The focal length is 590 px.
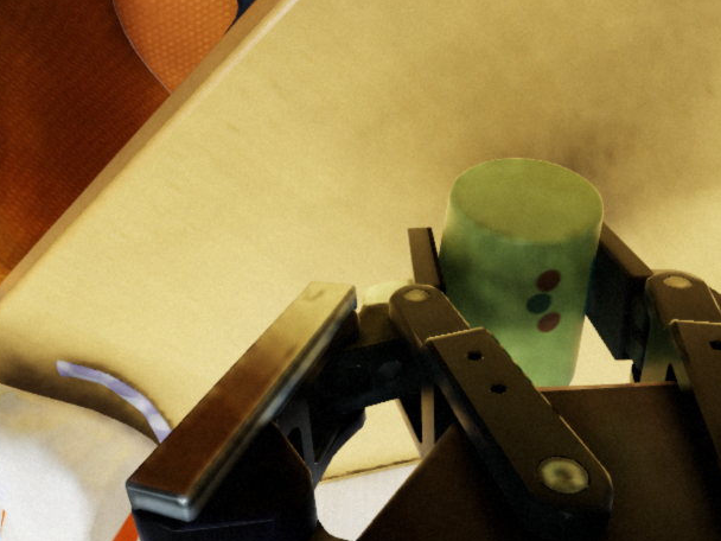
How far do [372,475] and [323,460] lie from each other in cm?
23.1

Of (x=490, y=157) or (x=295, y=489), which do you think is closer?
(x=295, y=489)

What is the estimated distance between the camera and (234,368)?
9.7 cm

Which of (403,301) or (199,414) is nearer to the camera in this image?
(199,414)

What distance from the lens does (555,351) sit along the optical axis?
0.150m

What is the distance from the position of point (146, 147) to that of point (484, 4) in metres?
0.107

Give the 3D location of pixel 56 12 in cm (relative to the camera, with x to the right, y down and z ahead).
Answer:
(-21.2, -18.0, 41.9)

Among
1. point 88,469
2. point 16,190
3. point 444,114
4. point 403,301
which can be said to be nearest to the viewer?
point 403,301

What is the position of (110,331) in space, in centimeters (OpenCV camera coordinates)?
(-10.4, 2.5, 25.0)

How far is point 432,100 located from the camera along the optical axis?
0.171 m

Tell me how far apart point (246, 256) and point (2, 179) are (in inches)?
10.16

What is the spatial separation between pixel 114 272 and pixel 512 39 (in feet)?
0.526

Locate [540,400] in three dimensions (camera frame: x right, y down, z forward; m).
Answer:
(0.026, 0.019, 0.084)

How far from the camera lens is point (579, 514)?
67 millimetres

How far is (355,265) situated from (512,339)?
87 millimetres

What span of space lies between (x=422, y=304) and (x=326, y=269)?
0.346 ft

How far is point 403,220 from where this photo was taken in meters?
0.204

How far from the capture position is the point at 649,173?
189mm

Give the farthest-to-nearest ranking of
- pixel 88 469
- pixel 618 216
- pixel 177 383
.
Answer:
pixel 177 383 > pixel 88 469 > pixel 618 216

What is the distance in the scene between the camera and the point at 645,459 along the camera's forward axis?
8.1 cm

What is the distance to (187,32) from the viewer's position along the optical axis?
46.3 centimetres

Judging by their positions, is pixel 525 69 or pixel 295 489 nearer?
pixel 295 489

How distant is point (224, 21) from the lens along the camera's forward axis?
45.5cm
